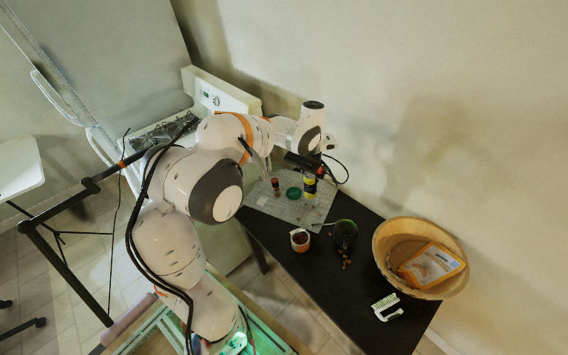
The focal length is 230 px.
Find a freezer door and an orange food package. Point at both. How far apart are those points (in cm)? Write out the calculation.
Freezer door: at (21, 41), depth ≈ 105.2 cm
Orange food package: at (432, 262), depth ≈ 84.1 cm
Offset across the image ≈ 194.6 cm
Depth offset = 105.2 - 84.1 = 21.1 cm
Distance = sqrt(offset across the image^2 + depth offset^2) = sqrt(194.6^2 + 21.1^2) = 195.7 cm
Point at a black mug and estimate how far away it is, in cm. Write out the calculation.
Position in the image: (344, 226)
Opposite edges: (336, 242), (355, 222)
Apparent size = sqrt((355 - 336)^2 + (242 - 222)^2) = 28 px
Actual size ≈ 11.8 cm
Depth = focal length * actual size / apparent size = 230 * 11.8 / 28 = 96.9 cm
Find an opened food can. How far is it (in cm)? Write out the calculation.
Position in the image: (299, 247)
Opposite edges: (298, 228), (302, 252)
Apparent size = sqrt((302 - 298)^2 + (252 - 228)^2) = 24 px
Actual size ≈ 10.1 cm
Depth = focal length * actual size / apparent size = 230 * 10.1 / 24 = 96.8 cm
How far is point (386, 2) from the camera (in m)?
0.64
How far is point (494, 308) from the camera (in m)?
0.91
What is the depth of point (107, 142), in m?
1.48
